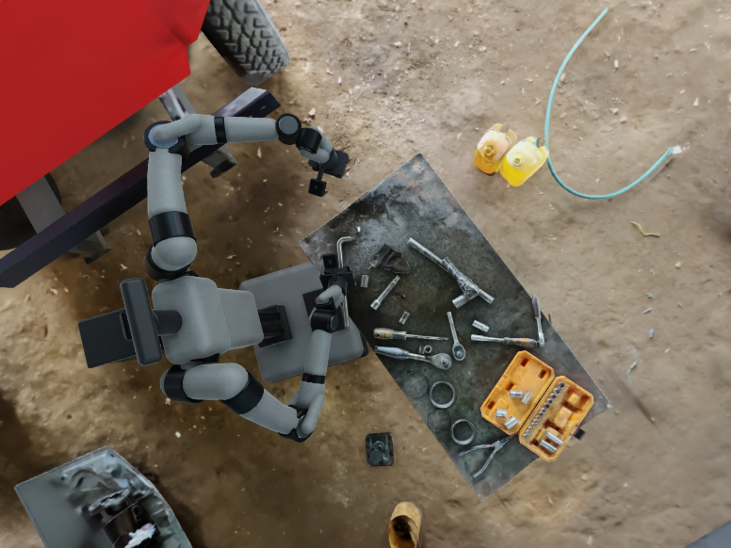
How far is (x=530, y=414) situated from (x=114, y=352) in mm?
1128

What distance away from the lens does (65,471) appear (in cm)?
240.9

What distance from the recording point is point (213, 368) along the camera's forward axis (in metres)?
1.086

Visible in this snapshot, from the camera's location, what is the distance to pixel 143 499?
91.69 inches

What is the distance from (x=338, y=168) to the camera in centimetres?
133.3

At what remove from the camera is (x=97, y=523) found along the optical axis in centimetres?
237.1

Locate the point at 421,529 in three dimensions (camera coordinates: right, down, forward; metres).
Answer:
(0.246, 1.111, 1.989)

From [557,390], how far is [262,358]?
1278 mm

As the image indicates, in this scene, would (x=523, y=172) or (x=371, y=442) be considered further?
(x=371, y=442)

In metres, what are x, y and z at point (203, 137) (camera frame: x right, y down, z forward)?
(-0.381, -0.326, 1.165)

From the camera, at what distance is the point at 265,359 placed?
83.02 inches

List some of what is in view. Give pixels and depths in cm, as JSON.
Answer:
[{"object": "yellow hollow cylinder", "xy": [401, 544], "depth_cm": 201.9}, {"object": "yellow plastic jug", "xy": [515, 165], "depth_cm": 193.7}, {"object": "teal hose", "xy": [560, 183], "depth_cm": 208.7}, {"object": "dark rounded rectangular block", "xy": [380, 454], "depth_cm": 214.4}, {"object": "orange plastic jug", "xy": [499, 136], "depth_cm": 197.9}, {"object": "open orange socket case", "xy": [516, 377], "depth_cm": 139.6}]

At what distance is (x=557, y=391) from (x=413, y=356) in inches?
17.72

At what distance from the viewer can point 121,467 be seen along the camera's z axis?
2.365m

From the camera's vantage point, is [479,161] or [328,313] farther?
[479,161]

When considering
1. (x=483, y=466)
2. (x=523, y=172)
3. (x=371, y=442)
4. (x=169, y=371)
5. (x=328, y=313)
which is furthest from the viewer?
(x=371, y=442)

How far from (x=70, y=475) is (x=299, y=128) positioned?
2.216 m

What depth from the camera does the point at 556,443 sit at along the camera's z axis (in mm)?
1361
